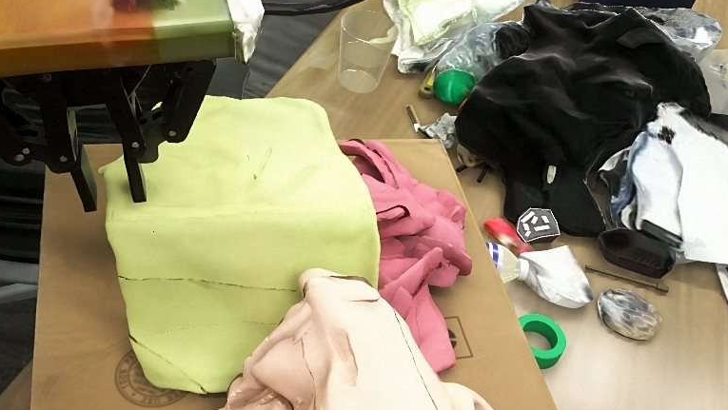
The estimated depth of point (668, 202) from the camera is 1.15 metres.
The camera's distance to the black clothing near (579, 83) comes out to 1.22 metres.
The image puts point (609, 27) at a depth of 1.28 metres.
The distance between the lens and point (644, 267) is 1.07 metres.
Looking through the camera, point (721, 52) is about 1.51 metres away.
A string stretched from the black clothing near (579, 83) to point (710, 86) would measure 0.35 metres.
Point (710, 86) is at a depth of 1.40 metres.
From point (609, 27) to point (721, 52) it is 0.37 metres.
